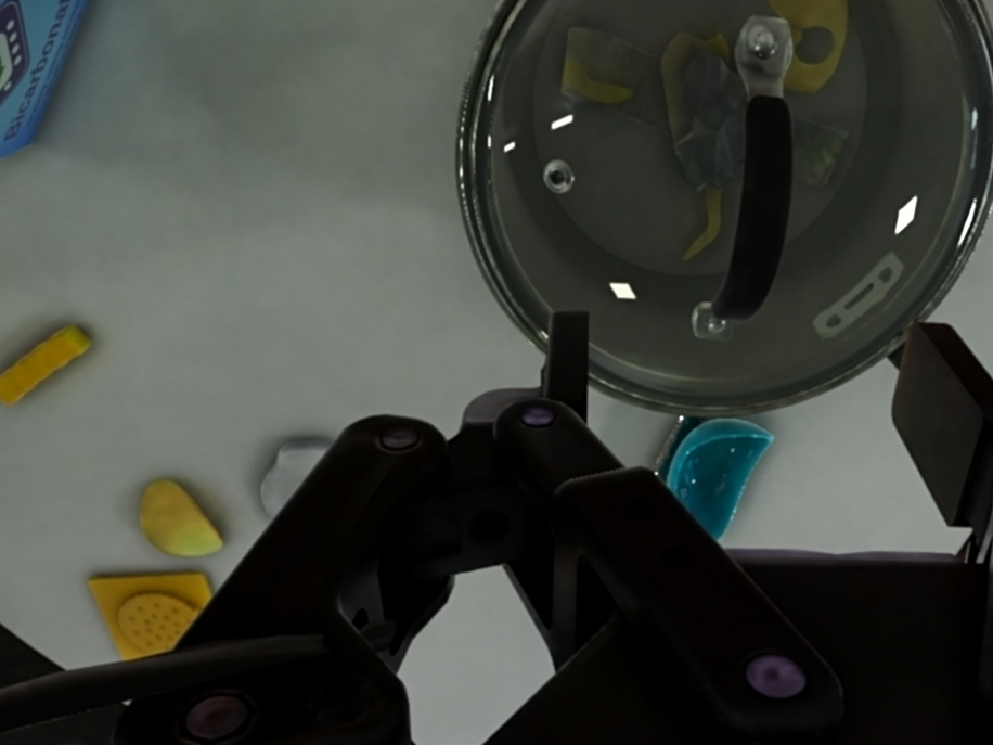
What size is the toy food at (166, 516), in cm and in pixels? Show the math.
True span ≈ 4.6 cm
Edges: (146, 489), (198, 556)
Span in pixels = √((198 − 146)² + (556 − 489)²) = 85 px
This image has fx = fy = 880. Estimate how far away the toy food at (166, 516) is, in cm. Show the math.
Distance from the camera = focal length × true span / span in pixels = 880 × 4.6 / 85 = 47.6 cm
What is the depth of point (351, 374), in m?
0.428
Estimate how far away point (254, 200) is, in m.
0.382
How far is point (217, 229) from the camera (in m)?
0.388
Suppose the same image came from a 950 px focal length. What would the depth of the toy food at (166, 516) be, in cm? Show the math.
Distance from the camera = focal length × true span / span in pixels = 950 × 4.6 / 85 = 51.4 cm
